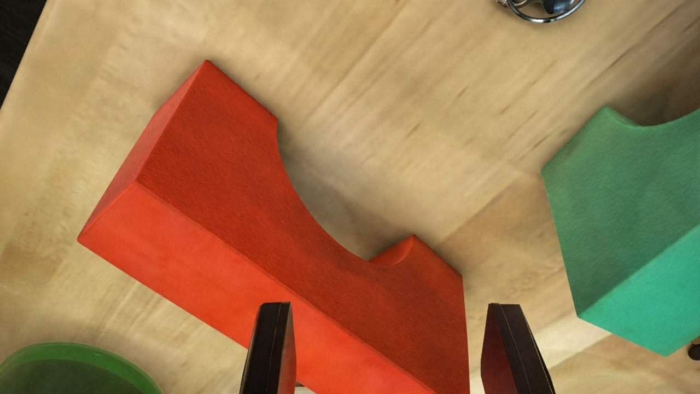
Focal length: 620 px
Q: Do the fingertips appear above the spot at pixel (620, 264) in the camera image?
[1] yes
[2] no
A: 2
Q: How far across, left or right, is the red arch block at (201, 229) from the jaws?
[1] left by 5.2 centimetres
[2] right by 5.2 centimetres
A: 1
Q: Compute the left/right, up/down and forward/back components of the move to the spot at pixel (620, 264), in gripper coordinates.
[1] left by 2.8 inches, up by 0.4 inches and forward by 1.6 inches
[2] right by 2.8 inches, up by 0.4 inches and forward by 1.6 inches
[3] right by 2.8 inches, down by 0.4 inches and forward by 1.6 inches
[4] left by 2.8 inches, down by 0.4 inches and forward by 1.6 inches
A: 3
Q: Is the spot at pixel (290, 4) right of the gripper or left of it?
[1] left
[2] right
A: 1
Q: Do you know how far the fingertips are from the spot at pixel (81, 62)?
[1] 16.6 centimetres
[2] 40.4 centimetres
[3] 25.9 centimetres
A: 1
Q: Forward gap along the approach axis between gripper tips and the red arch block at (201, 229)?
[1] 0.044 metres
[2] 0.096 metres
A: 1
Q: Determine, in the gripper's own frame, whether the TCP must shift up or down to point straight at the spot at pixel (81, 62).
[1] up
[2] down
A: 1
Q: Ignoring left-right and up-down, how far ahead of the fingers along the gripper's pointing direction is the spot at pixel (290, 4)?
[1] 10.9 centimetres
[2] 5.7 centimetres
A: 1
